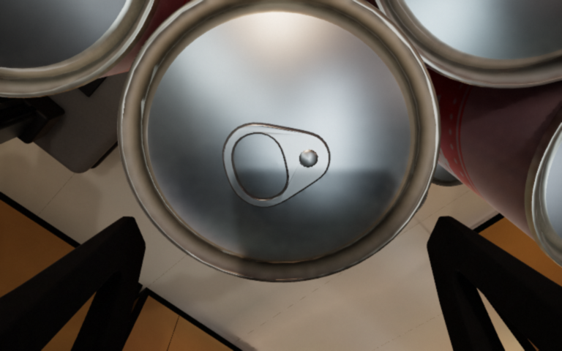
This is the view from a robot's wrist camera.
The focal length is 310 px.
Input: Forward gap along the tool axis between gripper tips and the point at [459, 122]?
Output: 0.042 m
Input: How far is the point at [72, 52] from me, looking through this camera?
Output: 0.070 m
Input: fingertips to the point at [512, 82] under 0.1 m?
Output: Yes
